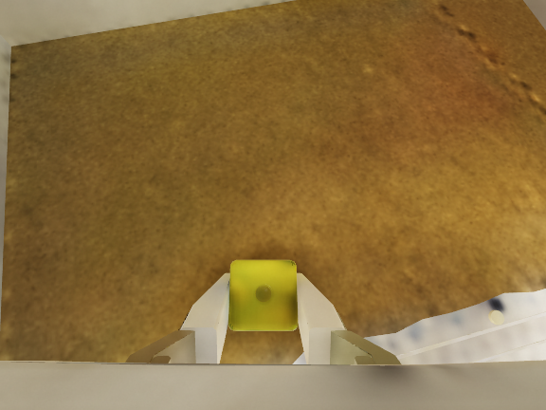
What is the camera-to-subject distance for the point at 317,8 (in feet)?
0.95

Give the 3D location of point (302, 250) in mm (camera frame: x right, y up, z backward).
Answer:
(20, -31, -208)

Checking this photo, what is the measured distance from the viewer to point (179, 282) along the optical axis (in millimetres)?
197

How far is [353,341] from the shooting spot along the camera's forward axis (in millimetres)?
108

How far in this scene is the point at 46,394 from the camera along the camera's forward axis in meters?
0.07

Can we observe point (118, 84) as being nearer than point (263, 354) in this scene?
No

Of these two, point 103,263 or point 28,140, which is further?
point 28,140

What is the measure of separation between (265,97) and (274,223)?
0.358 ft

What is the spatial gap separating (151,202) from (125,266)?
0.05 meters

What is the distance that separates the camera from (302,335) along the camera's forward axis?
0.13m

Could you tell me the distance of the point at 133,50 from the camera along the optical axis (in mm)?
262

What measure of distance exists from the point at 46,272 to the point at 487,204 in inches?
12.26

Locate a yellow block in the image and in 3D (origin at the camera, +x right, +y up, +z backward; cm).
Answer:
(250, 300), at (-1.1, -4.8, -15.3)

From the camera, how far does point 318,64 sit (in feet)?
0.87

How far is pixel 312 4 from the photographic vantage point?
290 millimetres

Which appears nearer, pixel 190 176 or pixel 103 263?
pixel 103 263

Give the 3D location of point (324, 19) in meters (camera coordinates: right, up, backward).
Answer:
(0.048, 0.173, -0.284)

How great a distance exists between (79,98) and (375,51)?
0.26m
